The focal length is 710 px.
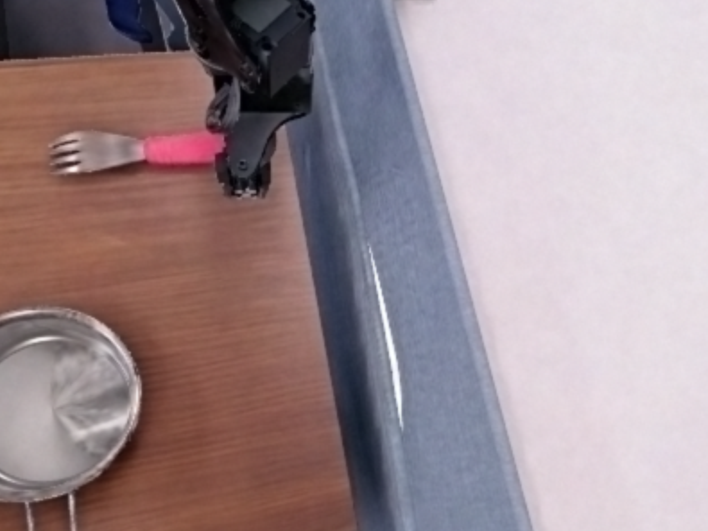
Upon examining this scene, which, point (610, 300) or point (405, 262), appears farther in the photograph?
point (610, 300)

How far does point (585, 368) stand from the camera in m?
0.425

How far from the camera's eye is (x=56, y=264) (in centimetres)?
43.8

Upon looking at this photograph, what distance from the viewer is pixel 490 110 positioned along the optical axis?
48.4 centimetres

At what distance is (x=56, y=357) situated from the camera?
0.418m

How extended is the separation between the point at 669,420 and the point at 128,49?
3.196 feet

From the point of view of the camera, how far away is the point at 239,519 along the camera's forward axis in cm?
39.5

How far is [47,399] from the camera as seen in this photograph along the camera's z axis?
410 millimetres

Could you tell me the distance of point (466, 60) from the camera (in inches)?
19.52

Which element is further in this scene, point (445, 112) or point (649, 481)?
point (445, 112)

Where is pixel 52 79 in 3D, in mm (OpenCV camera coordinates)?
(-179, -110, 479)

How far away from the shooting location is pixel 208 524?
393mm

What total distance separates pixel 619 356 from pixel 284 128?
0.863ft

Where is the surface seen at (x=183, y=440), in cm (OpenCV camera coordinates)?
(-9.3, 9.9, 40.8)

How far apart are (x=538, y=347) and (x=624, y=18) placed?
270 millimetres

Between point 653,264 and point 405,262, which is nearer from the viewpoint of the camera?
point 405,262

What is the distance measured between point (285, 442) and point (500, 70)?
289 mm
